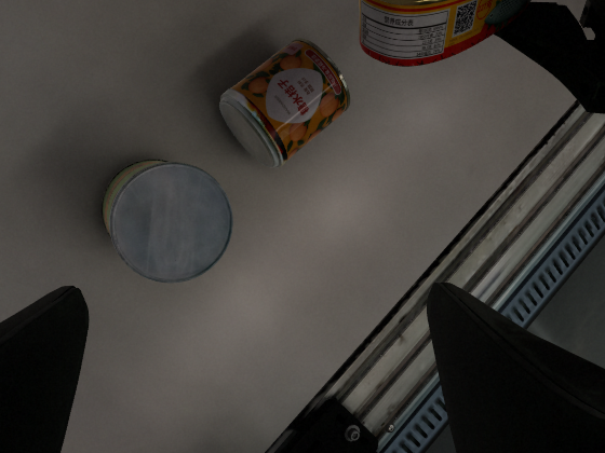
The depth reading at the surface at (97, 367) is 434 mm.
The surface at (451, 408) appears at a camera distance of 133 mm.
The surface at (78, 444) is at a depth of 436 mm.
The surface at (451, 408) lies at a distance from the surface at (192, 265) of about 255 mm.
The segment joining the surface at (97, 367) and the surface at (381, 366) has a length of 251 mm.
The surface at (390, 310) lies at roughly 530 mm from the camera.
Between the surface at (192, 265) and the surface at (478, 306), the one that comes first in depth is the surface at (478, 306).
